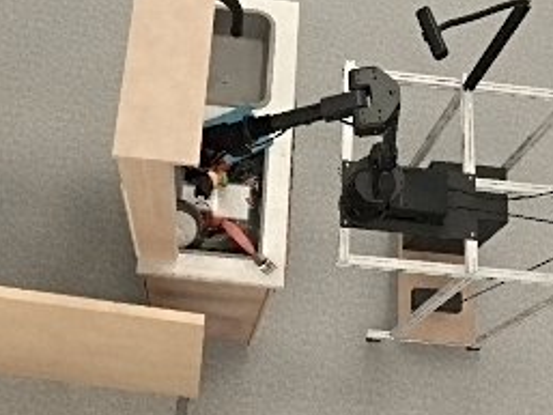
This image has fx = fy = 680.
From the camera's viewpoint, the farther of the spot at pixel (x=280, y=231) and the spot at pixel (x=375, y=233) is the spot at pixel (x=375, y=233).
Along the camera's viewing axis, the spot at pixel (x=104, y=205) is 6.7 feet out.
For the spot at pixel (x=543, y=276) versus the spot at pixel (x=450, y=37), closer to the camera is the spot at pixel (x=543, y=276).
Measured in 3D, the distance from the spot at pixel (x=375, y=233) to the spot at pixel (x=321, y=5) is 2.8 feet.
As the crow flies, the spot at pixel (x=358, y=289) to the spot at pixel (x=450, y=37) is 3.2 feet.
